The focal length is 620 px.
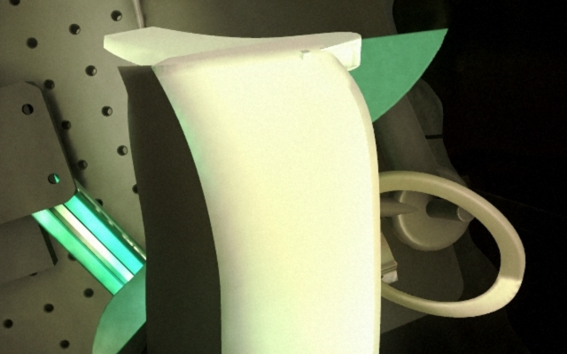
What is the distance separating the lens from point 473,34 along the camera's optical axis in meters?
1.212

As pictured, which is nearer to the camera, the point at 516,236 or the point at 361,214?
the point at 361,214

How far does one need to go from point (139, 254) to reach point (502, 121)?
937 mm

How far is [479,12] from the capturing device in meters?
1.151

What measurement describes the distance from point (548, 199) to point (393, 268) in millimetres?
799

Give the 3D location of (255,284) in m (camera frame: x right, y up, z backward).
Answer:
(-0.006, -0.023, -0.133)

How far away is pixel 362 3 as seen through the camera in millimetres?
406

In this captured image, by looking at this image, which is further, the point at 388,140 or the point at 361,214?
the point at 388,140

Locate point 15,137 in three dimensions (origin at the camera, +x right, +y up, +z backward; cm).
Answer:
(-14.6, 2.1, -33.7)

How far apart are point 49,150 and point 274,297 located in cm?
25.1

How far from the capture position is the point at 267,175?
0.129 m

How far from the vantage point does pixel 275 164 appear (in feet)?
0.417

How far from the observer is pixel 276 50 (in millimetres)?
136

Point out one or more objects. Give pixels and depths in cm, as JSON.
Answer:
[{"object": "curved white shell", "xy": [271, 229], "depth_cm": 12.8}]

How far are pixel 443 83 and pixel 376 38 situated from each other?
1.078 metres

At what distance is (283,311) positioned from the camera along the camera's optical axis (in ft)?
0.411

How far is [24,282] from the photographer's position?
0.377 meters

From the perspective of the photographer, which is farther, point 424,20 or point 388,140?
point 424,20
